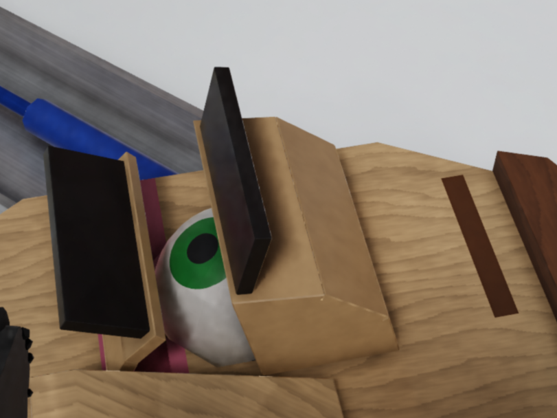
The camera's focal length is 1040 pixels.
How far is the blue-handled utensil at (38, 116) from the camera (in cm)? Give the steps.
Real span ≈ 1.2 cm
Opposite edges: (30, 133), (48, 100)
Apparent span = √((48 - 30)² + (133 - 100)²) = 38 px
Distance from the camera = focal length × real span / apparent span = 1040 × 1.2 / 38 = 32.8 cm
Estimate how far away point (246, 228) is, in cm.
20.5
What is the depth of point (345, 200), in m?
0.246
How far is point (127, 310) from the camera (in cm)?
21.8
